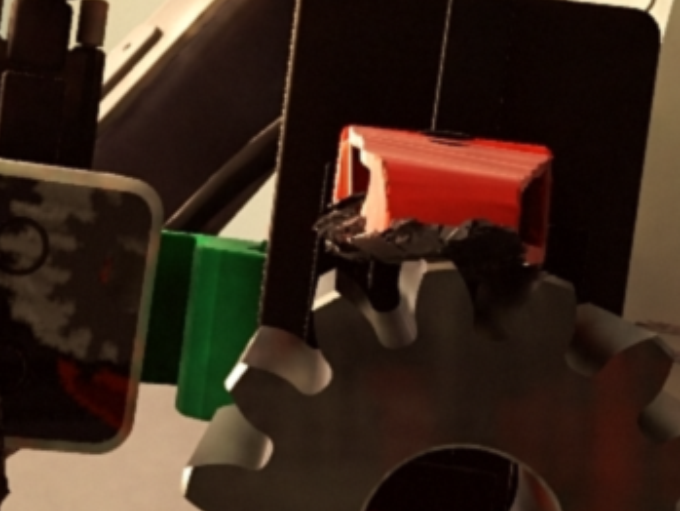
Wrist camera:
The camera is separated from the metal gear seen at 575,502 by 92 mm.
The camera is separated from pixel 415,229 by 94 mm.
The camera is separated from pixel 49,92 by 192 mm.
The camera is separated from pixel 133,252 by 185 mm.
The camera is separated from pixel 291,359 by 101 mm.
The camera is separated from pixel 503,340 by 91 mm.
